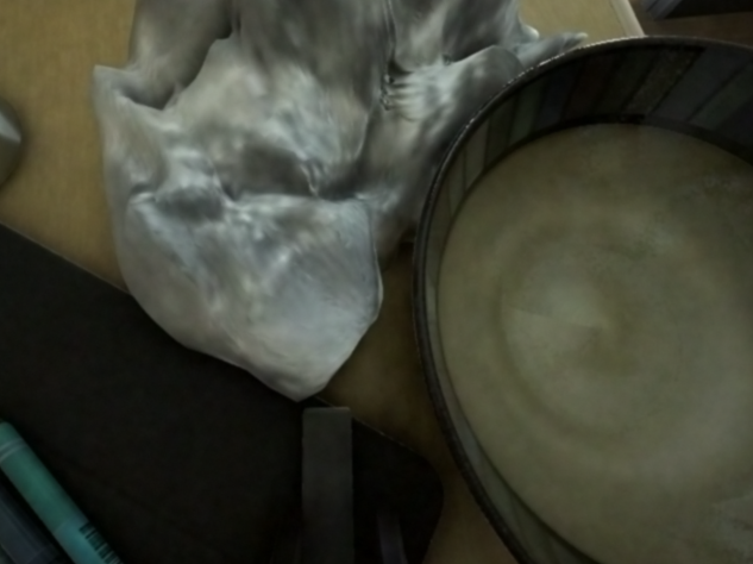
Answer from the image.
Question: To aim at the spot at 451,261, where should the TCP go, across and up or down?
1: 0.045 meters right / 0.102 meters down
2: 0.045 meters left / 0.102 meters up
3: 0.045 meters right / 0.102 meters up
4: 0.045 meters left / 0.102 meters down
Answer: 3: 0.045 meters right / 0.102 meters up

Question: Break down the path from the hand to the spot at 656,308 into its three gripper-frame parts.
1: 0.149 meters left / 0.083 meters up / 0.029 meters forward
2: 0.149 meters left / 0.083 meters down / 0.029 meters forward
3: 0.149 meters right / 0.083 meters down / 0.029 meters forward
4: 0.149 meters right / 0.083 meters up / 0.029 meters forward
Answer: 4: 0.149 meters right / 0.083 meters up / 0.029 meters forward

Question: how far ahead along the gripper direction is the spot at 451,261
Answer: 0.005 meters.

